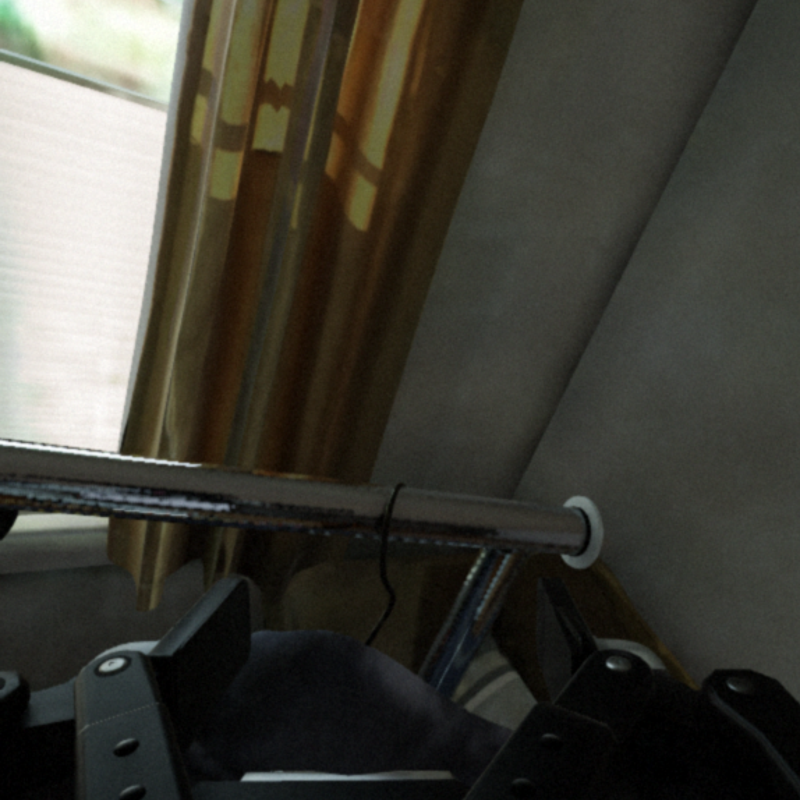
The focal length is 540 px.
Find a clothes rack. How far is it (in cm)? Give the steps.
Pixel: (110, 487)
Edge pixels: (189, 523), (197, 461)
Span in pixels = sqrt((197 - 189)^2 + (523 - 461)^2) = 63 px
Physical span ≈ 2.4 cm
Depth = focal length * physical span / span in pixels = 540 * 2.4 / 63 = 20.6 cm
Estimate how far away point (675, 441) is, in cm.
154.0
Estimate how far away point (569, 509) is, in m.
0.286
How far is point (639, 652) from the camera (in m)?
0.109
